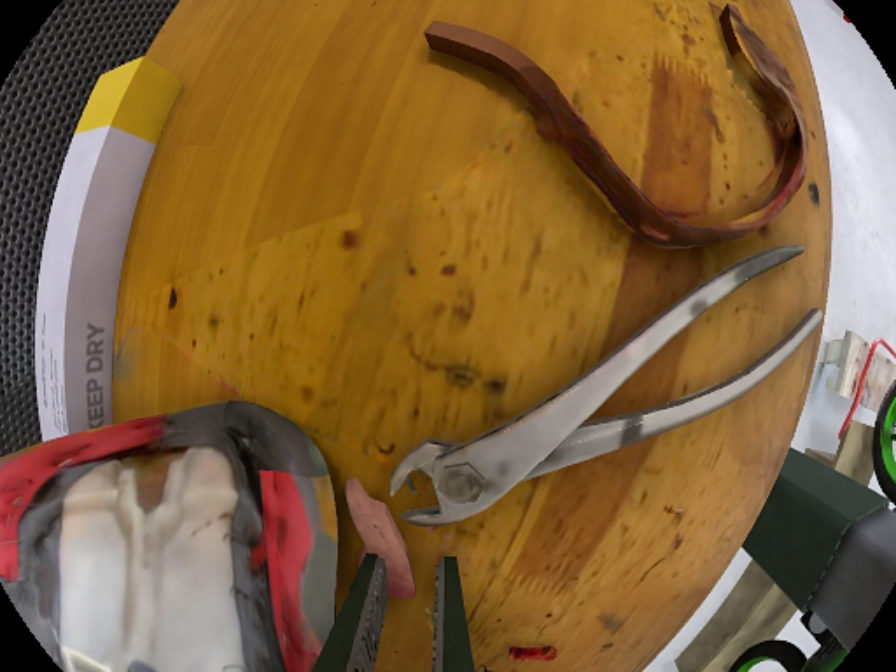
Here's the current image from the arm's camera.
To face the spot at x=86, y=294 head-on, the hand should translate 17 centimeters to the left and 12 centimeters up.
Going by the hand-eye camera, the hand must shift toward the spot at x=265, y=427 up.
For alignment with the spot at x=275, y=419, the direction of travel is left.
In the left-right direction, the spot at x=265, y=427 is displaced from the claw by 5 centimeters to the left.
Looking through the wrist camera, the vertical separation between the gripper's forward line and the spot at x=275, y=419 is 6 centimeters up.
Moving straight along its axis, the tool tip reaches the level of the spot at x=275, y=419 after 1 centimeter.
